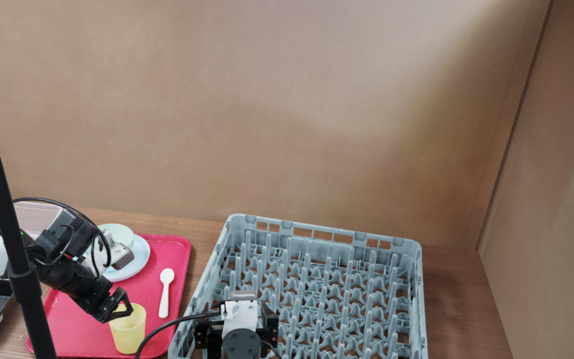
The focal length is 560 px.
**Question:** Estimate depth: the grey dishwasher rack at (356, 256).
**Answer:** 1.46 m.

**Question:** From the camera's viewpoint, is the white spoon at (169, 277) closer in than the surface at (52, 183)? True or false?
**Answer:** True.

**Question:** What's the camera depth reading for the surface at (261, 7)?
**Answer:** 1.26 m.

**Question:** Depth to the surface at (374, 32), please.
**Answer:** 1.27 m.

